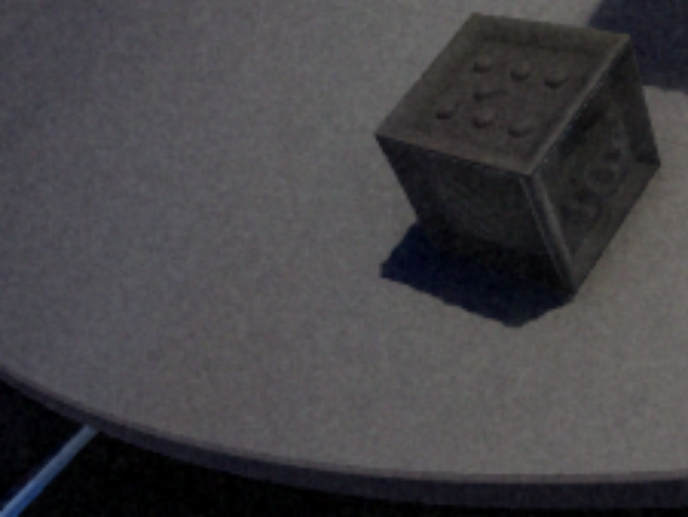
From the lens, the gray block at (521, 123) is about 25.8 cm away.
The straight-line distance between point (206, 503) and the gray block at (521, 123) is 103.2 cm.
Comparing point (163, 50) with point (344, 344), the nearer to the camera is point (344, 344).
In the real scene, point (188, 500) and point (68, 203) are separated by 87.5 cm, point to point.
The distance from the camera to point (447, 509) is 108.0 cm.
Of point (188, 500) and point (686, 481), the one with the larger depth is point (188, 500).
Looking through the camera, point (68, 203) is about 41.3 cm away.
